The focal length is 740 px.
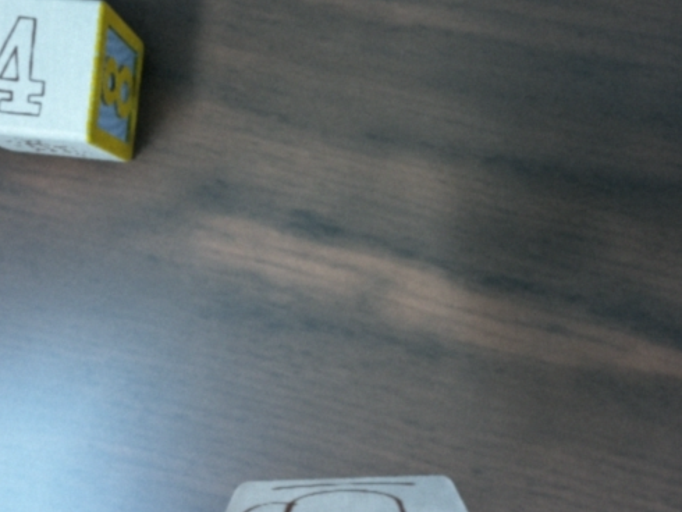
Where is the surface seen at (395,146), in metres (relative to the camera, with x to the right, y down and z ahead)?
(0.014, -0.027, 0.183)

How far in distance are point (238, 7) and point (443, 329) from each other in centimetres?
9.5

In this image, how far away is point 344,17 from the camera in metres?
0.183

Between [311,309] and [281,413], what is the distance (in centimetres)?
2.7

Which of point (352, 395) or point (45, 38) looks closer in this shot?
point (45, 38)

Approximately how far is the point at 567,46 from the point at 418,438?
0.340 ft

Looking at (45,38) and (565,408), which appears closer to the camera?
(45,38)

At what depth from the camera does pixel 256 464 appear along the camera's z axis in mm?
182

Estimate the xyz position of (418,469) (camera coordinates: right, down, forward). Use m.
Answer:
(0.019, 0.052, 0.181)

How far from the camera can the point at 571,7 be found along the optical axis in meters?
0.183

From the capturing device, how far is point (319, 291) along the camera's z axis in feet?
0.598

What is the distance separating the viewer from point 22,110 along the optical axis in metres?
0.153

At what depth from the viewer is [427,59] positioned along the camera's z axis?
183mm

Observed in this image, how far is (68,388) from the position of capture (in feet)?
0.600

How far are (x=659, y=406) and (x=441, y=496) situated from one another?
0.109 m

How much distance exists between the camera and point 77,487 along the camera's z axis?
0.599ft

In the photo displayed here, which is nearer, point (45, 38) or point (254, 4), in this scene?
point (45, 38)

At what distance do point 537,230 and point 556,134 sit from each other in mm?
24

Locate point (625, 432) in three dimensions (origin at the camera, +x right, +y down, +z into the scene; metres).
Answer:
(0.070, 0.043, 0.181)

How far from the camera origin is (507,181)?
0.598 feet

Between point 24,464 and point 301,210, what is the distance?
0.304ft
